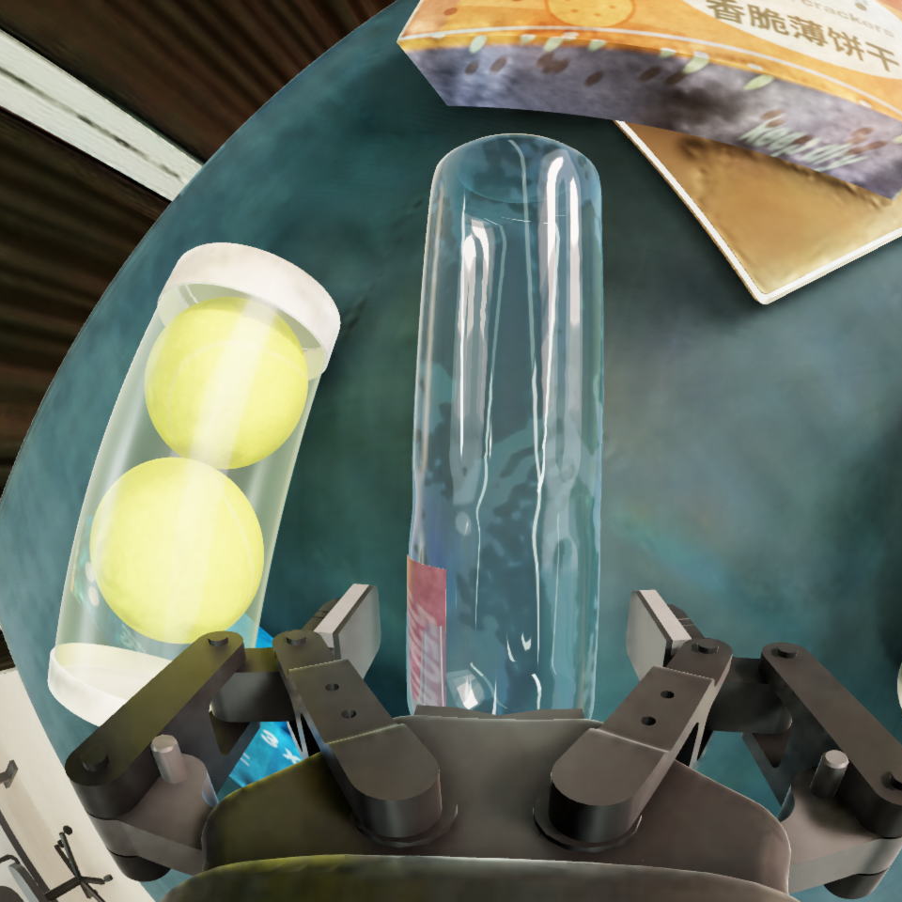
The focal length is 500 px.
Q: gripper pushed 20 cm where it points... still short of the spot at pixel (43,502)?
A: Nope.
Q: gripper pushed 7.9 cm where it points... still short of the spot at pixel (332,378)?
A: Nope.
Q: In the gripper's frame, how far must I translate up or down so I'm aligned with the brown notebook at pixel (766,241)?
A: Up by 12.6 cm.
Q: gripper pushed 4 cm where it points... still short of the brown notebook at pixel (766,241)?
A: Nope.
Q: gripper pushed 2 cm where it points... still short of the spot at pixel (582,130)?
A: Yep.
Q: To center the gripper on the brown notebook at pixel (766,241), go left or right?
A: Right.
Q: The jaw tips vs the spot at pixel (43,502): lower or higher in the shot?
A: Lower.
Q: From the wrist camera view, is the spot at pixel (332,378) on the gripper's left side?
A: Yep.
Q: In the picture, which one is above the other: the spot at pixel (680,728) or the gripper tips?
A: The gripper tips.
